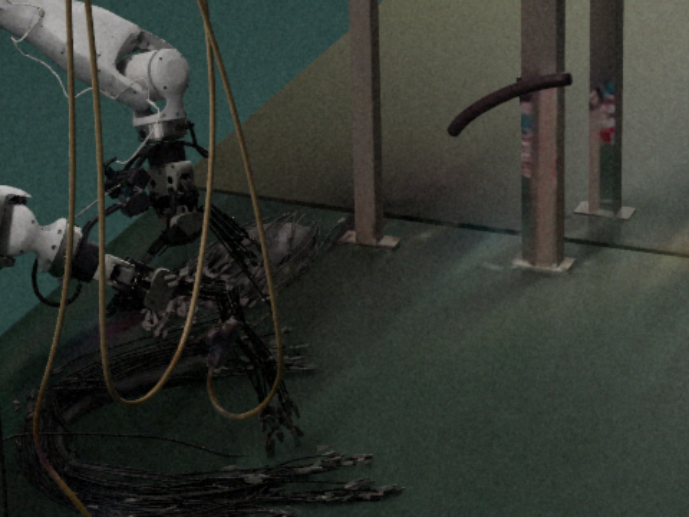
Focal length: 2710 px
the depth at the spot at pixel (x=49, y=32)? Use m. 4.03 metres
What's the range from the camera to the spot at pixel (x=310, y=387)? Use m. 4.19 metres
The spot at pixel (x=198, y=440) is how far from the camera? Use m. 4.04 metres
How far away does the spot at pixel (x=622, y=392) sit from the point where this was shot? Use m. 4.14 metres
Checking: how far is the spot at pixel (x=383, y=379) from the spot at pixel (x=198, y=440)? Use m. 0.33 metres
